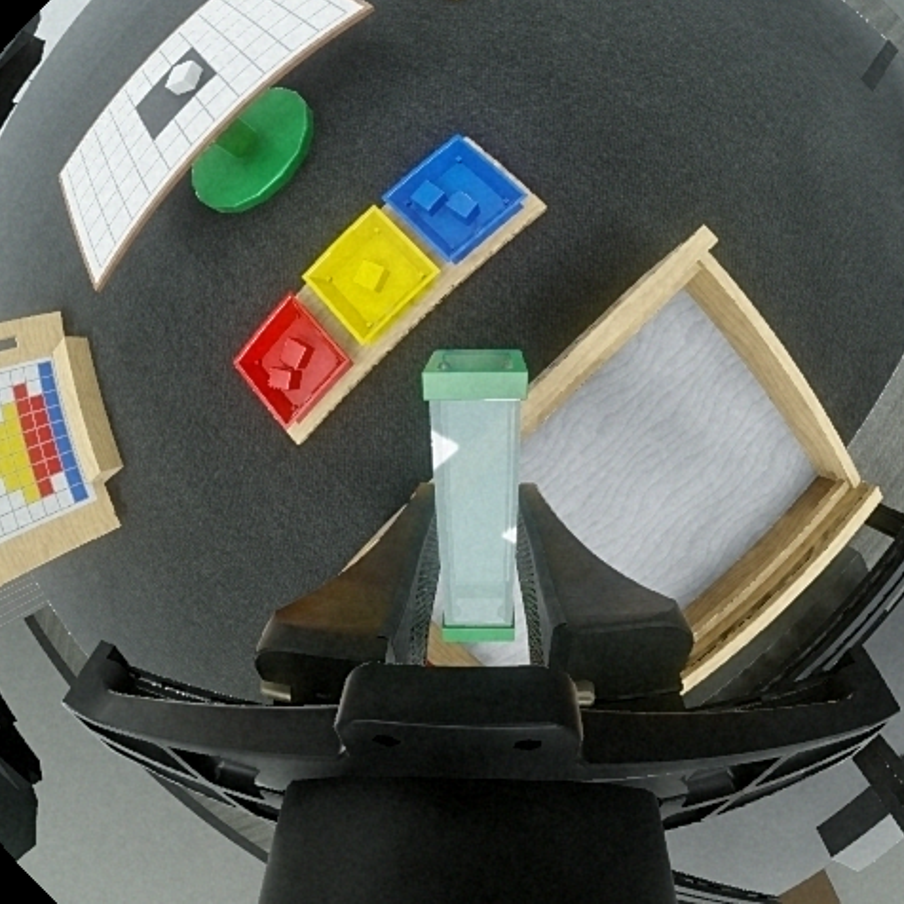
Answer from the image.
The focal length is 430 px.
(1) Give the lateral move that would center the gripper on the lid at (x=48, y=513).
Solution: left: 35.6 centimetres
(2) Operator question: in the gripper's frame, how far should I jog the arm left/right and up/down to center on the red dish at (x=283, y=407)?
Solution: left: 12.1 centimetres; down: 1.4 centimetres
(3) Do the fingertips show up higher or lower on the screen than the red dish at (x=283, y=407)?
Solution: lower
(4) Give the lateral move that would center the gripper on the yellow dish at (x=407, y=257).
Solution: left: 4.3 centimetres
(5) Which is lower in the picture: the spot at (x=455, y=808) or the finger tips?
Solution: the spot at (x=455, y=808)
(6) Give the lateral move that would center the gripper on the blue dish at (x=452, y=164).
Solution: left: 1.8 centimetres
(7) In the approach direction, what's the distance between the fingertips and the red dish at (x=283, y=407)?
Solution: 11.8 centimetres
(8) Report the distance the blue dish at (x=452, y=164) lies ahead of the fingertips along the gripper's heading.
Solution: 16.0 centimetres
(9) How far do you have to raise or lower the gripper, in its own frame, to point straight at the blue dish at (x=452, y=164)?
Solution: up: 12.5 centimetres
